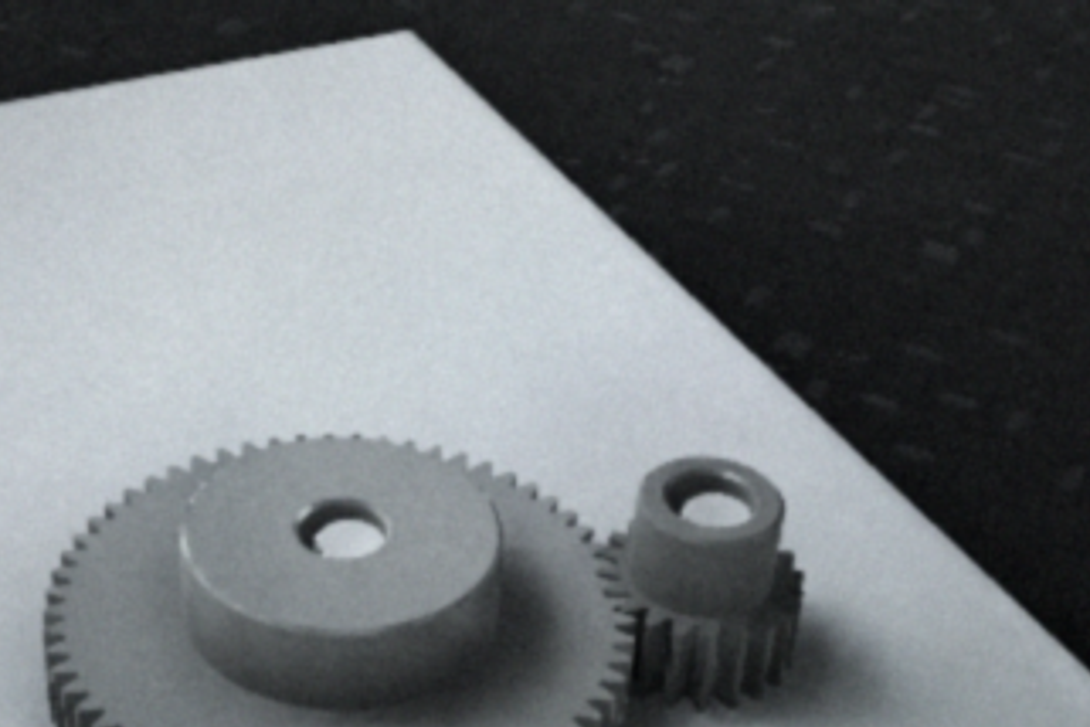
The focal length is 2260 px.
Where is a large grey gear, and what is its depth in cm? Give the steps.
Location: (351, 670)
Edge pixels: (44, 660), (631, 660)
Span in pixels = 631 - 44 = 587 px
Actual span ~ 6.1 cm
Distance from the camera = focal length * actual span / span in pixels = 2260 * 6.1 / 587 = 23.5 cm
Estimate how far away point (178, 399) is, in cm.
28.8
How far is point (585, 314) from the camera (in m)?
0.307
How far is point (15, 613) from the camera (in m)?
0.254
